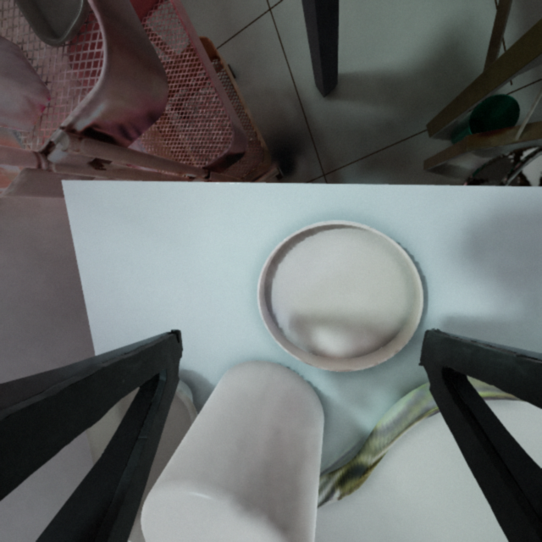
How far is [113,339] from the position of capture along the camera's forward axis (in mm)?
201

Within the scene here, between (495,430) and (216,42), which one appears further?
(216,42)

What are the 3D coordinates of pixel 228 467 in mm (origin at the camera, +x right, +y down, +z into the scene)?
(-18, 83, 98)

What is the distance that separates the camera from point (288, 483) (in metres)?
0.10

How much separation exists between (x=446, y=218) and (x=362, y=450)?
15.8 centimetres

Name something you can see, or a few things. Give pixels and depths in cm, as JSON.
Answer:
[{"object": "pink trolley cart", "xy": [143, 83], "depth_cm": 26.8}]

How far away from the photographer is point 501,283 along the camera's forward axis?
0.381ft

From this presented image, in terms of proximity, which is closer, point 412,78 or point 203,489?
point 203,489

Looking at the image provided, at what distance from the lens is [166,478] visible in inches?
3.99

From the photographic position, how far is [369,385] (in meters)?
0.15

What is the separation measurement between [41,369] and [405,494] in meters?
0.50

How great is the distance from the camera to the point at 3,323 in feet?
1.12

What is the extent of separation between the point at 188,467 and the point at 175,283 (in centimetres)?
10.8

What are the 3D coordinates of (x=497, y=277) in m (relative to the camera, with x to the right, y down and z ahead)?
(0.114, 0.003, 0.116)

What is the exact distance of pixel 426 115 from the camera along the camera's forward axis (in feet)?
2.56

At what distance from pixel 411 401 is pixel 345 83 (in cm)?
102.3

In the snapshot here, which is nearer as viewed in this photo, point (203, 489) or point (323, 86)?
point (203, 489)

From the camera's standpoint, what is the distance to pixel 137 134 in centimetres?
32.5
